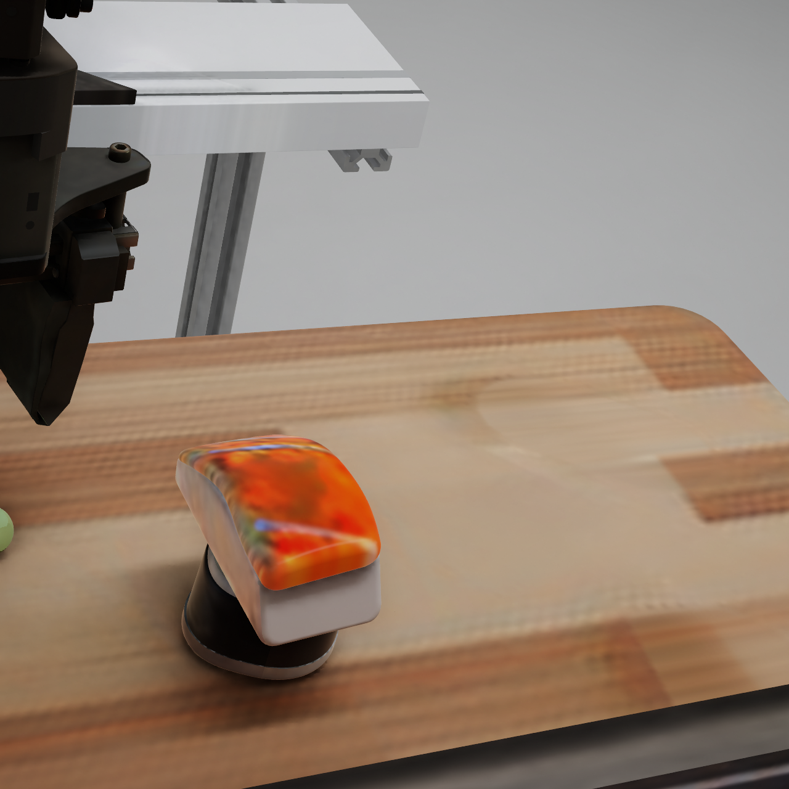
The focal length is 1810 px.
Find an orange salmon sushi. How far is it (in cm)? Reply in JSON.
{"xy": [316, 522], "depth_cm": 40.0}
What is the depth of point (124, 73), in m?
0.634
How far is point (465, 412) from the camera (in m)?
0.536
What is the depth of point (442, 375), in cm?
55.0
